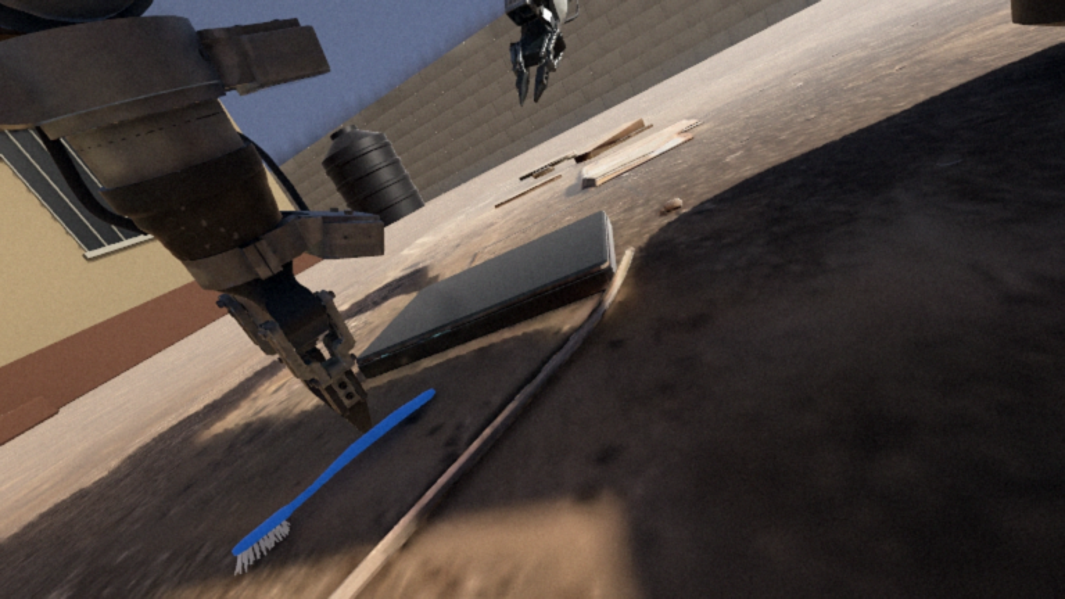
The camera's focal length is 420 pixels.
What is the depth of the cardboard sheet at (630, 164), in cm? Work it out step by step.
Real size ≈ 24.1 cm
Opposite edges: (596, 182), (691, 133)
Apparent size = √((691 − 596)² + (182 − 133)²) = 107 px
Distance from the camera = focal length × real size / apparent size = 420 × 24.1 / 107 = 94.6 cm
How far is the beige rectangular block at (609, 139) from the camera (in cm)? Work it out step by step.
Real size ≈ 28.2 cm
Opposite edges: (575, 161), (643, 119)
Apparent size = √((643 − 575)² + (161 − 119)²) = 80 px
Distance from the camera = focal length × real size / apparent size = 420 × 28.2 / 80 = 148.1 cm
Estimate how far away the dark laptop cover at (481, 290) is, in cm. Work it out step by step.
Real size ≈ 30.8 cm
Opposite edges: (377, 335), (607, 237)
Apparent size = √((607 − 377)² + (335 − 237)²) = 250 px
Distance from the camera = focal length × real size / apparent size = 420 × 30.8 / 250 = 51.7 cm
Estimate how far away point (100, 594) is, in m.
0.331
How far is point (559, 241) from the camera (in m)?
0.525
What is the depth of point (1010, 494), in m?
0.126
